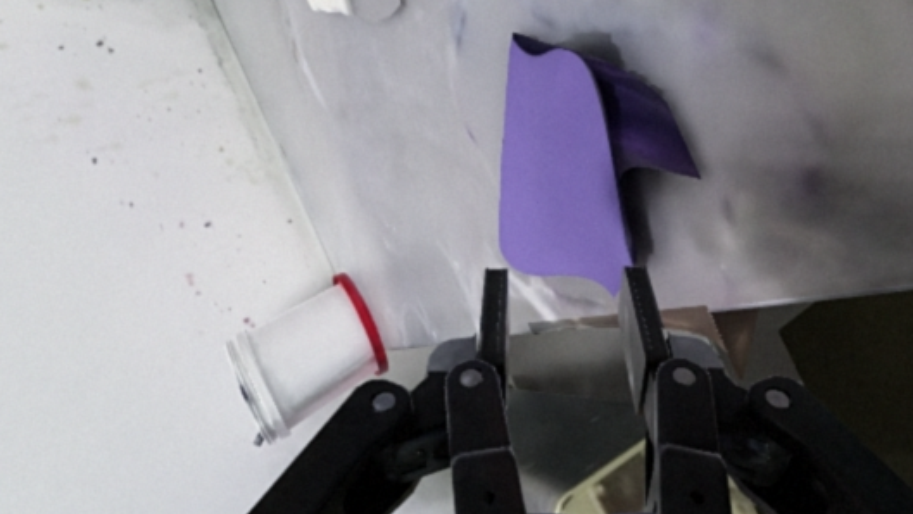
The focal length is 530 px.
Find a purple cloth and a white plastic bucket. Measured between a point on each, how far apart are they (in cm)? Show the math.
Purple cloth: pixel (596, 114), depth ≈ 17.5 cm
White plastic bucket: pixel (290, 387), depth ≈ 77.0 cm
Difference across the image ≈ 46.8 cm
Depth difference = 77.0 − 17.5 = 59.5 cm
Total distance = √(difference across the image² + depth difference²) = √(46.8² + 59.5²) = 75.7 cm
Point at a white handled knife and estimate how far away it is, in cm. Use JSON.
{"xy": [333, 2], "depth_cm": 37.4}
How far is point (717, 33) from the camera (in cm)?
14.4
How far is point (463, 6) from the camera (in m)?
0.251
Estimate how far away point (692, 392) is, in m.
0.114
